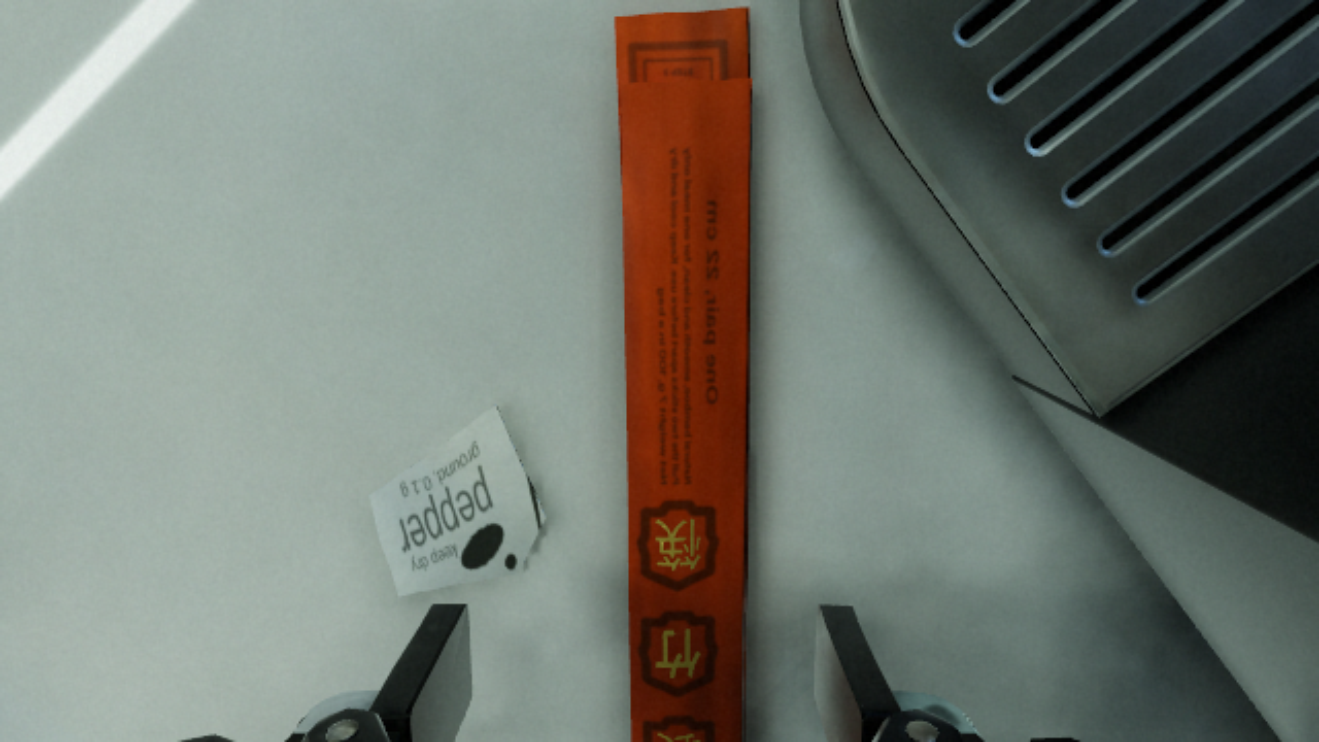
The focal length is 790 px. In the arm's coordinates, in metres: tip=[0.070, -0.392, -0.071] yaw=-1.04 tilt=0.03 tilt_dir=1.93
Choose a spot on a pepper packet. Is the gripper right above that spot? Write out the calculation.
Pepper packet: pixel (448, 524)
Spot straight below the gripper: (642, 604)
Gap right in the picture ~ -0.046 m
Gap up in the picture ~ 0.017 m
Picture right, in the arm's axes = (cos(yaw), sin(yaw)) = (cos(-1.04), sin(-1.04)) = (0.506, -0.862)
Picture up, in the arm's axes = (-sin(yaw), cos(yaw)) = (0.862, 0.506)
Move = gap right * picture right + gap up * picture up = -0.046 * (0.506, -0.862) + 0.017 * (0.862, 0.506) = (-0.009, 0.048) m
Goal = tip + move = (0.070, -0.392) + (-0.009, 0.048) = (0.061, -0.344) m
Length of the move = sqrt((-0.009)**2 + 0.048**2) = 0.049 m
Lined up (within 0.02 m)? 0.049 >= 0.02, so no
